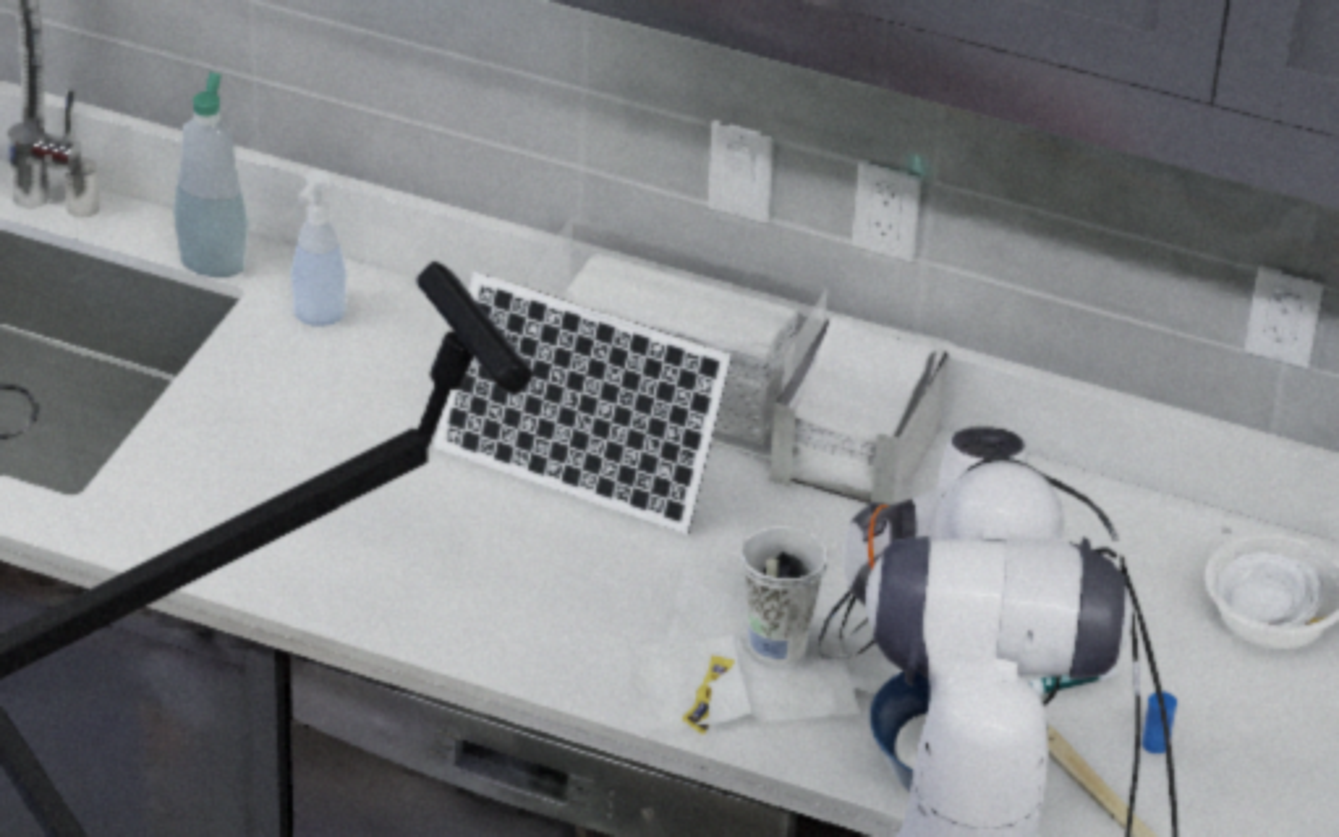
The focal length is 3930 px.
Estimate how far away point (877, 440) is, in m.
4.20
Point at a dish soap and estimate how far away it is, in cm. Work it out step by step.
Location: (205, 234)
Endpoints: (177, 173), (237, 173)
Size in the image = 237 - 177 = 60 px
True size ≈ 7.0 cm
Distance from the camera = focal length · true size / size in the image = 3930 · 7.0 / 60 = 458.5 cm
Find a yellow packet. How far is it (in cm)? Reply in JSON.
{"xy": [696, 715], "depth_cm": 399.3}
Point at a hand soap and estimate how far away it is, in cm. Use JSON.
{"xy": [325, 278], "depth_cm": 442.5}
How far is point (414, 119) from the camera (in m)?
4.43
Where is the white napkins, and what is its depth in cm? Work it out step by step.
Location: (673, 670)
Endpoints: (635, 687), (846, 671)
Size in the image = √((846 - 635)² + (687 - 671)²) = 212 px
True size ≈ 22.0 cm
Distance from the camera = focal length · true size / size in the image = 3930 · 22.0 / 212 = 407.8 cm
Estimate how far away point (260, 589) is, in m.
4.12
